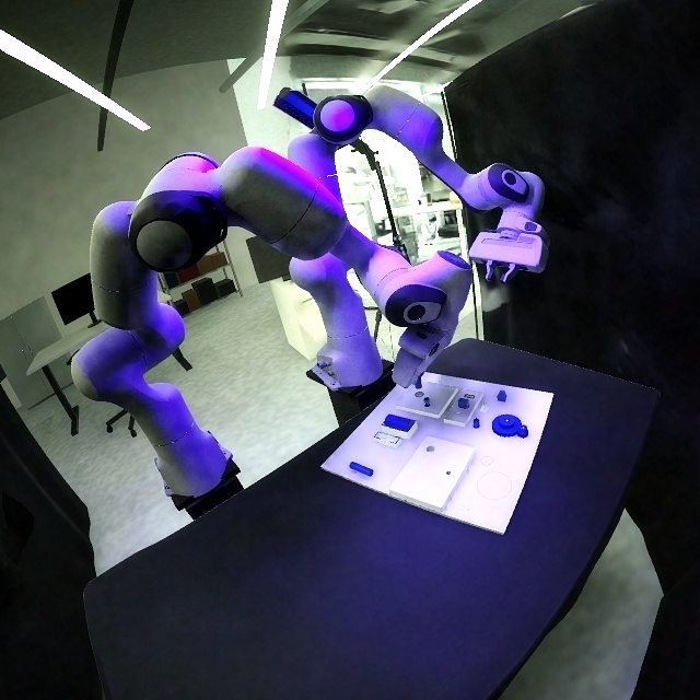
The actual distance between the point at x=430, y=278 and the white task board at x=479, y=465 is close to 350 mm.
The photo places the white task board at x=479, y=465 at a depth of 611 mm.
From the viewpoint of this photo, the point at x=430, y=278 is 581 mm away.
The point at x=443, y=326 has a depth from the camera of 649 mm.
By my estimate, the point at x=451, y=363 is 946 mm from the camera.
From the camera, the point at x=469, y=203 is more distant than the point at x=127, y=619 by 395 mm.
